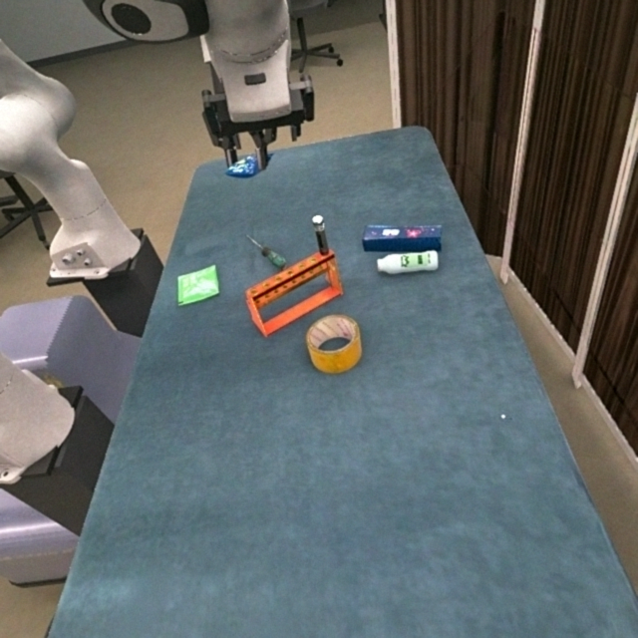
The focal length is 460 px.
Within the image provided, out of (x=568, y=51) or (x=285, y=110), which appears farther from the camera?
(x=568, y=51)

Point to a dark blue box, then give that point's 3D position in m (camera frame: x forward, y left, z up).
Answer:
(378, 234), at (0.963, -0.124, 0.176)

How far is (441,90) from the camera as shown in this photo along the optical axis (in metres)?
1.507

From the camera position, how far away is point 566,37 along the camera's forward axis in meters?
1.042

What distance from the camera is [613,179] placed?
99.7cm

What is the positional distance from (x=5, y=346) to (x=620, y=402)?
4.878 feet

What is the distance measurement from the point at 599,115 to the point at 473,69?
0.524m

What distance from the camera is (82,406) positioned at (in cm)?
83.3

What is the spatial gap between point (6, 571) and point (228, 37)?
1.309 m

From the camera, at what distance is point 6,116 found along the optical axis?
0.822 meters

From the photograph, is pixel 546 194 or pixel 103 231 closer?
pixel 103 231

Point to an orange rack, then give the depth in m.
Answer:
[256, 301], 0.859 m

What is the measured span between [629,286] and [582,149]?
0.342m

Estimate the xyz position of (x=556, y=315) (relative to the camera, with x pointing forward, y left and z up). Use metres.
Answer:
(1.502, -0.777, 0.011)

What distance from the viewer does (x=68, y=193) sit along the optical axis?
0.969m

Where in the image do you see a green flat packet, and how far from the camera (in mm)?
(208, 286), 990 mm

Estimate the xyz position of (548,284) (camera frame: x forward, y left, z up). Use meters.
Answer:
(1.492, -0.745, 0.112)

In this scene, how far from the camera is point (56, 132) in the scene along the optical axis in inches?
35.95

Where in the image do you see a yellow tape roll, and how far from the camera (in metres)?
(314, 335), 0.802 metres

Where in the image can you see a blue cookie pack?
(248,166)

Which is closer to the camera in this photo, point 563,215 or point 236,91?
point 236,91

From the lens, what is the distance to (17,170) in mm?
868
